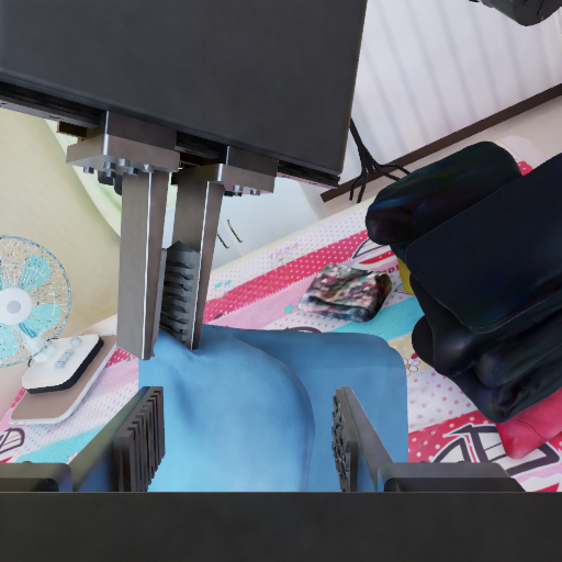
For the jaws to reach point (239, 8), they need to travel 0.1 in left, 5.4 in up and 0.7 in forward.
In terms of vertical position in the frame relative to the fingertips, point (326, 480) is further down.
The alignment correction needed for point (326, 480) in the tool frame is 1.5 in right and 3.3 in down.
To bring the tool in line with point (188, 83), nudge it left.
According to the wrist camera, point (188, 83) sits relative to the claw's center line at 4.4 in up.
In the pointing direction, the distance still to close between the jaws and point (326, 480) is 4.2 in.
